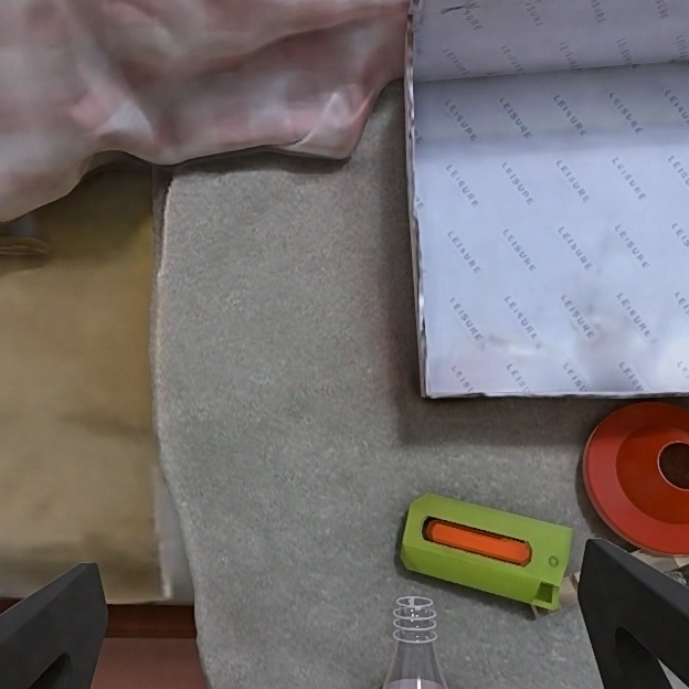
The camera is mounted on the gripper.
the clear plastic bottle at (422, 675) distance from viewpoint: 24.9 centimetres
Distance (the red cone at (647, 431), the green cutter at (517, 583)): 9.3 centimetres
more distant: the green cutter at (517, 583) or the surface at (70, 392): the surface at (70, 392)
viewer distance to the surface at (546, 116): 29.7 centimetres
